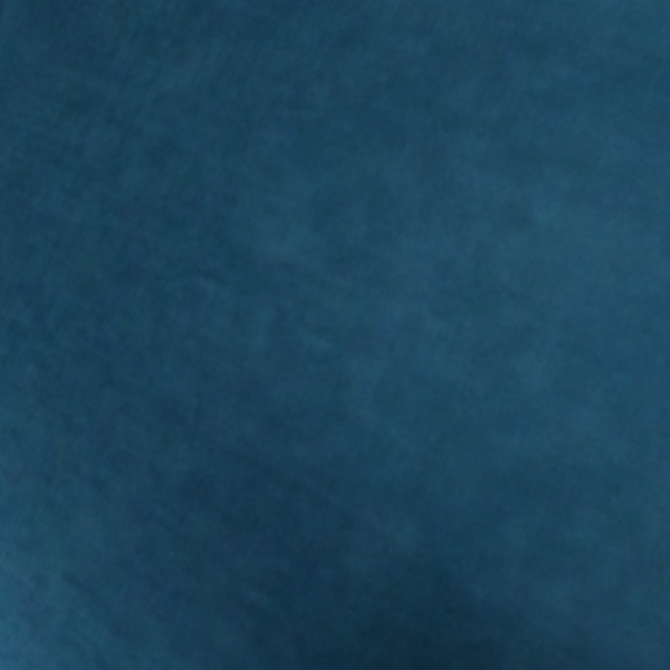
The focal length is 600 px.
> Work out which of the spot at [486, 55] and the spot at [19, 74] is closer to the camera.
The spot at [486, 55].
> Work out which of the spot at [416, 224] and the spot at [114, 8] is closer to the camera.
The spot at [416, 224].
> Work out which of the spot at [435, 42] and the spot at [20, 112] is closer to the camera.
The spot at [435, 42].
> From this vantage point, how far off is the spot at [594, 137] (meters)? Roughly is fine.
0.11 meters.
> Checking: how far is the spot at [435, 42] from the spot at [20, 112] (meters)? Roughly is fine.
0.10 meters.
